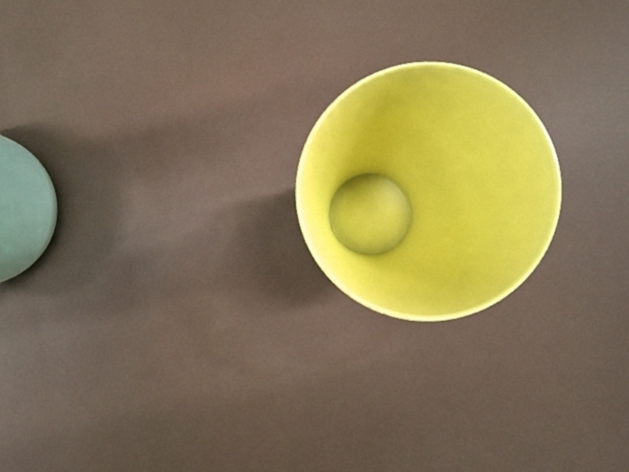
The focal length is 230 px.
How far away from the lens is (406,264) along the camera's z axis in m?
0.117

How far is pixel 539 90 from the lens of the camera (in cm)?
15.0

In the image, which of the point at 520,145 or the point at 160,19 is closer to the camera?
the point at 520,145

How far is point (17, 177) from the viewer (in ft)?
0.425

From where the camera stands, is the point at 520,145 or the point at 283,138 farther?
the point at 283,138

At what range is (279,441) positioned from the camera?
0.515ft

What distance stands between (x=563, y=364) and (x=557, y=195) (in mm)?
152

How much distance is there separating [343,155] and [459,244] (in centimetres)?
6.3

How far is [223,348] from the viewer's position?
0.157 m

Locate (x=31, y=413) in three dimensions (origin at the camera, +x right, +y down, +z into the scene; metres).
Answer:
(-0.198, 0.124, 0.162)

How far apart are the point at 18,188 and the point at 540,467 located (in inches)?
13.97

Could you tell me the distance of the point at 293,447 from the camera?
6.16 inches

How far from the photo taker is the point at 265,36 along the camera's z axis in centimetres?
15.4

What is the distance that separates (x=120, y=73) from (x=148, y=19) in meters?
0.042

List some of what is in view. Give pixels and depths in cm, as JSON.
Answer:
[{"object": "yellow cup", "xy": [409, 229], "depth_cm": 14.6}]

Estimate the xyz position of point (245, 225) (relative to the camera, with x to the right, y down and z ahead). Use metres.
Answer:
(-0.047, -0.007, 0.156)

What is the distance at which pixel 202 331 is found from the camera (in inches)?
6.21
